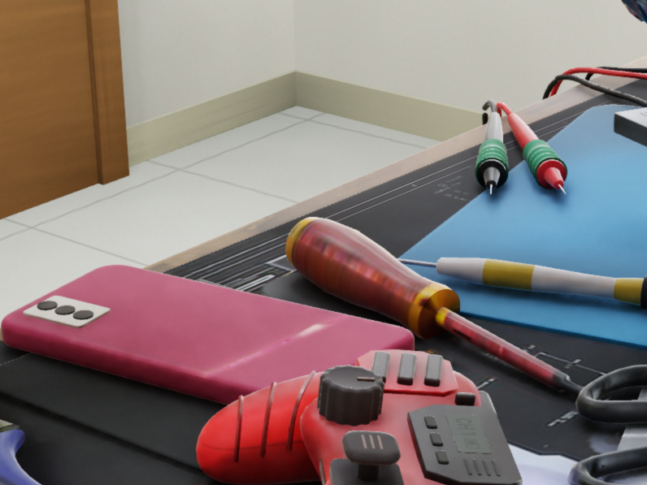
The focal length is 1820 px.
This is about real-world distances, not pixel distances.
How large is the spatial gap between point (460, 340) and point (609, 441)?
10.4cm

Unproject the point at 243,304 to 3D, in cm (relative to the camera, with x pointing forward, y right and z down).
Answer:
(77.6, -3.4, 2.6)

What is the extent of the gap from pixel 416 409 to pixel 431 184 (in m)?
0.345

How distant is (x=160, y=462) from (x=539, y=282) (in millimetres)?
209

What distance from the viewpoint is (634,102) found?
3.463 feet

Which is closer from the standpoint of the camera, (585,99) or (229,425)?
(229,425)

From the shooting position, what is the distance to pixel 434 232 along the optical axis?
0.879 metres

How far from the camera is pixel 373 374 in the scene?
0.610 m

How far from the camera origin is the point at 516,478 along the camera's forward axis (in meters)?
0.571

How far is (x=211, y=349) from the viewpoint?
2.409ft

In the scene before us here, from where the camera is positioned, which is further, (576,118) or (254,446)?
(576,118)

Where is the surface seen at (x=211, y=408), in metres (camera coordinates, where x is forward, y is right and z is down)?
(0.711, -0.044, 0.065)

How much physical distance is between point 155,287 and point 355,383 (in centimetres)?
21.0

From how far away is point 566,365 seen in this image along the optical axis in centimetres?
74.5

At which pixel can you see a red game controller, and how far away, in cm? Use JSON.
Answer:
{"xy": [427, 410], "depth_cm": 60.9}

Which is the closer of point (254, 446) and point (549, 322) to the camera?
point (254, 446)

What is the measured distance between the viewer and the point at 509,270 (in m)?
0.806

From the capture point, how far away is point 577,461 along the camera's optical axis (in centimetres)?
67.1
